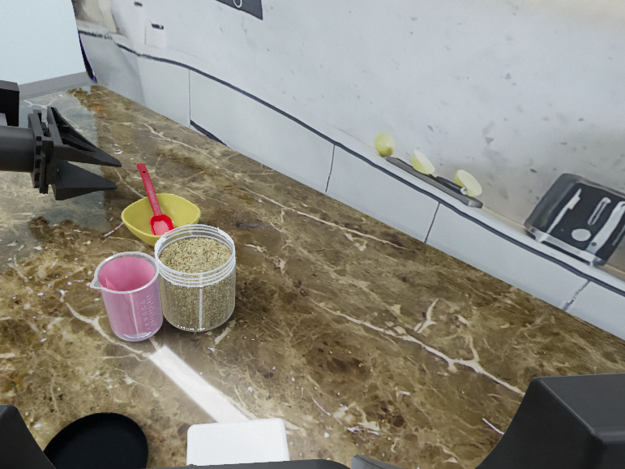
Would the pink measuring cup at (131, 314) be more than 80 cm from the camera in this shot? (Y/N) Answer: N
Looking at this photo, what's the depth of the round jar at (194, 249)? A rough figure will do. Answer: 46 cm
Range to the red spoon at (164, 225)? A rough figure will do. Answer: 57 cm
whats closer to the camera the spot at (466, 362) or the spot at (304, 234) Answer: the spot at (466, 362)
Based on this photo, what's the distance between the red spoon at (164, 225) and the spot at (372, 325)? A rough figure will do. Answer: 31 cm
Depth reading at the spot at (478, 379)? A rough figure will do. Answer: 46 cm
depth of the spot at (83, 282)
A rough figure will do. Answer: 49 cm
